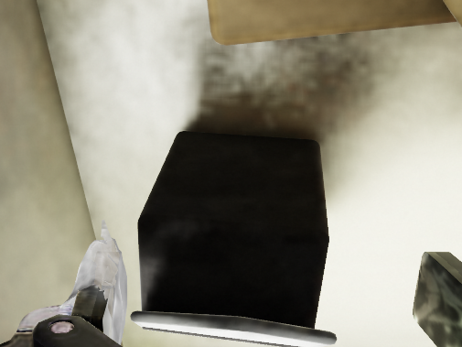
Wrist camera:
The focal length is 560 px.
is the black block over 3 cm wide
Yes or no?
yes
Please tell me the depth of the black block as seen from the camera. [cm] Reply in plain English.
The range from the camera to the black block is 18.2 cm.
